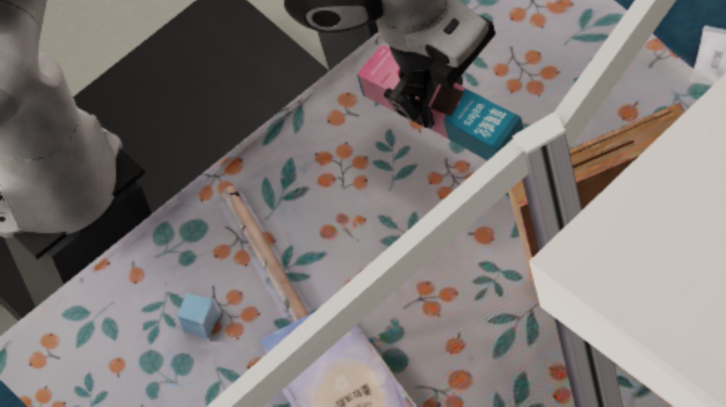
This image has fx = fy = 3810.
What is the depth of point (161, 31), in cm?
545.1
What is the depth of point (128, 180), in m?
4.61
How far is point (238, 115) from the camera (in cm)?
534.6
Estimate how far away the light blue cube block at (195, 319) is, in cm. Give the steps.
True span ≈ 4.8 cm
Opposite edges: (191, 334), (203, 297)
Span in pixels = √((203 - 191)² + (334 - 297)²) = 39 px
Distance from the camera = focal length × true span / span in pixels = 3810 × 4.8 / 39 = 468.9 cm
